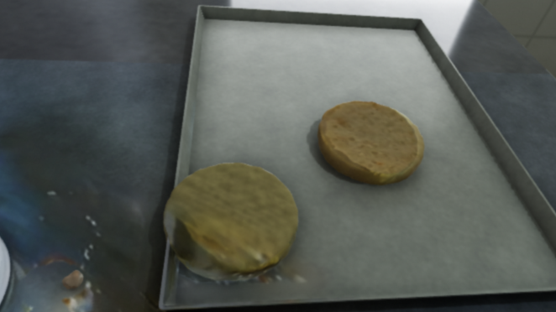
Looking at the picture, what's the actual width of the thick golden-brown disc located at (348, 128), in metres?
0.080 m.

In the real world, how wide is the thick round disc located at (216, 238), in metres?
0.078 m.

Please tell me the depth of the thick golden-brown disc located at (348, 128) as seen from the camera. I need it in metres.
0.298 m.

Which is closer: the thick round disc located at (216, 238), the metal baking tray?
The thick round disc.

